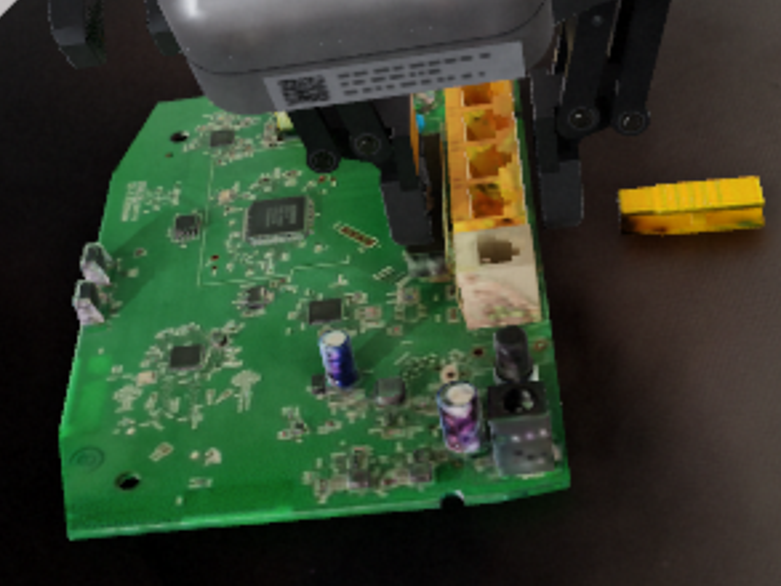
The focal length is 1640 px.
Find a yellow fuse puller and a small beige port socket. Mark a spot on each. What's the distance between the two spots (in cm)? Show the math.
Yellow fuse puller: at (635, 211), depth: about 36.3 cm
Small beige port socket: at (513, 299), depth: about 34.1 cm
Difference in the image plane: about 3.5 cm
Depth difference = 36.3 - 34.1 = 2.2 cm
Distance = sqrt(difference in the image plane^2 + depth difference^2) = sqrt(3.5^2 + 2.2^2) = 4.1 cm
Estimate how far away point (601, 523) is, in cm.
30.4
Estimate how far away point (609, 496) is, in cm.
30.9
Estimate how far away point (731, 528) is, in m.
0.30
